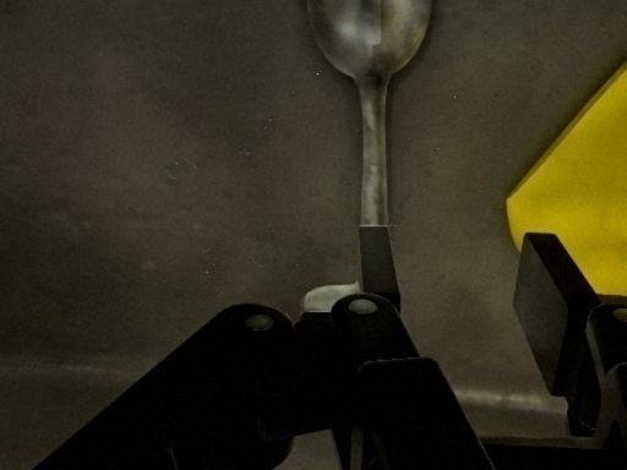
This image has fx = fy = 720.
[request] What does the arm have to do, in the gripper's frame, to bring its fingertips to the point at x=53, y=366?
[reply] Shift 138 mm left, 87 mm down and 80 mm forward.
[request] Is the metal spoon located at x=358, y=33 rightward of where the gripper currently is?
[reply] no
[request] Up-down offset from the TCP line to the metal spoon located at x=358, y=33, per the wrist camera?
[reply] That's 44 mm up, gripper frame.
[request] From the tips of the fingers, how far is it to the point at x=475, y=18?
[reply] About 91 mm straight-line.
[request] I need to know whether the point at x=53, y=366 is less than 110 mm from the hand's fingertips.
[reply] no
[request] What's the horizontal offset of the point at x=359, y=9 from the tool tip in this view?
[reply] 21 mm left, more or less.
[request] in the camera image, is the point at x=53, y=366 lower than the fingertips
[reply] Yes.
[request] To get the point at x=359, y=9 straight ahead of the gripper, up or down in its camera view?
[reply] Up, as the camera sees it.
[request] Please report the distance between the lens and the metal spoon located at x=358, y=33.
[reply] It's roughly 212 mm from the lens.
